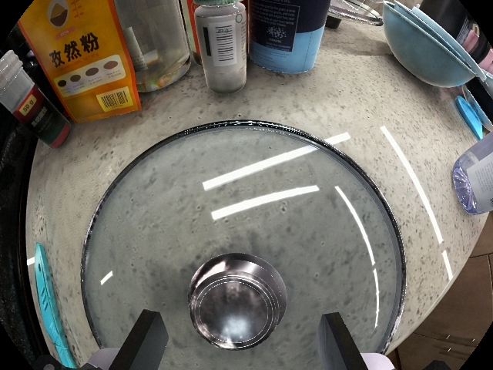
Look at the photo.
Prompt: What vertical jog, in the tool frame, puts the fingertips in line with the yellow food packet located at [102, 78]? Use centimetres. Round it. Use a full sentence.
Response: In the tool frame, the up-or-down offset from the tool line to the yellow food packet is 16cm up.

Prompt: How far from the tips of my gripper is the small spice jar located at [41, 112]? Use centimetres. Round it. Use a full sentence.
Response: Distance from the claw tips to the small spice jar located at [41, 112] is estimated at 27cm.

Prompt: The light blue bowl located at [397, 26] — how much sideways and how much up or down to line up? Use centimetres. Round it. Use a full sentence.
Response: The gripper is lined up with the light blue bowl located at [397, 26] once it moves 23cm right and 29cm up.

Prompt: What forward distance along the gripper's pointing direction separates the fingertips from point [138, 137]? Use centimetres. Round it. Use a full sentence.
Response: The along-axis distance from the fingertips to point [138, 137] works out to 10cm.

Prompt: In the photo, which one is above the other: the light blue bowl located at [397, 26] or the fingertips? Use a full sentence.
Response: The light blue bowl located at [397, 26] appears above the fingertips in the photo.

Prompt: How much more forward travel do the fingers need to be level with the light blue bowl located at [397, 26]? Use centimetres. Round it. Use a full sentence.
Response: The forward offset of the light blue bowl located at [397, 26] from the gripper's fingertips along the approach axis is 13cm.

